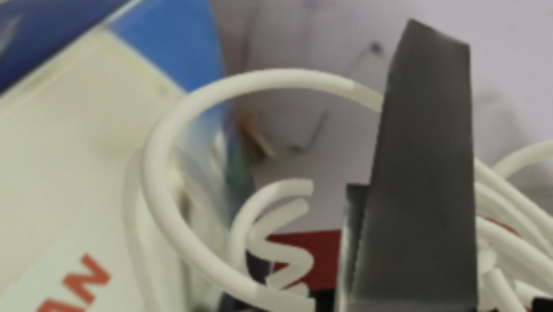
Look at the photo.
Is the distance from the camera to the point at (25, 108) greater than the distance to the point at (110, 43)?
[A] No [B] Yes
A

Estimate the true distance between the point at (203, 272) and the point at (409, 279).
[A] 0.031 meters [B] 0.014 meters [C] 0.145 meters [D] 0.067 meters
D

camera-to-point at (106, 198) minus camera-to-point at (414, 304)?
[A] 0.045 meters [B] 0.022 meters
A

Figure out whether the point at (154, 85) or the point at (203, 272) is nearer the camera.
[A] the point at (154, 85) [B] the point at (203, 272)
B

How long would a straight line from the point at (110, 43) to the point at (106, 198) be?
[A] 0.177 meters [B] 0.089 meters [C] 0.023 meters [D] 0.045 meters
D

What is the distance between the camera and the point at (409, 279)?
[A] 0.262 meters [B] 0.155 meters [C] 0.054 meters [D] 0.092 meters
D

